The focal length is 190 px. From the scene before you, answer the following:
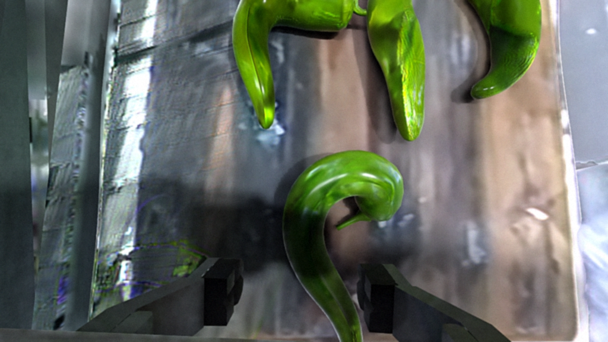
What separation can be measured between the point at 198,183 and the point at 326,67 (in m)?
0.161

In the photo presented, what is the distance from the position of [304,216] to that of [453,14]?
0.839 feet

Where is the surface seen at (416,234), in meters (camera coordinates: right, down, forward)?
(0.104, 0.059, 0.173)

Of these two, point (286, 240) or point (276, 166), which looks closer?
point (286, 240)

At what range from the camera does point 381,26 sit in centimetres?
15.5

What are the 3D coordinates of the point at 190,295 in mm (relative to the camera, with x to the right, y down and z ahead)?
(-38, 42, 63)

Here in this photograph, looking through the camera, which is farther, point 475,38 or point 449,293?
point 475,38

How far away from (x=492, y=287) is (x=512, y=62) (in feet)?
0.663

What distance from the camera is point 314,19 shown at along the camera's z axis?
16.0 cm

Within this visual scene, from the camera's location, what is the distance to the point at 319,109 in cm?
17.7

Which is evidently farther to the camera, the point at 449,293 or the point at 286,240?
the point at 449,293

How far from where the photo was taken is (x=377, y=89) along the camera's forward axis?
182 millimetres

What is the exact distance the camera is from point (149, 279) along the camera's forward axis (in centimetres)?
15.5

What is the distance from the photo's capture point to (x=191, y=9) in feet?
0.577

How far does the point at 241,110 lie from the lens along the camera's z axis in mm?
173

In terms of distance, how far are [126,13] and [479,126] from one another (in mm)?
348

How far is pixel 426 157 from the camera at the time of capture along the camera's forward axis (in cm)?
17.9
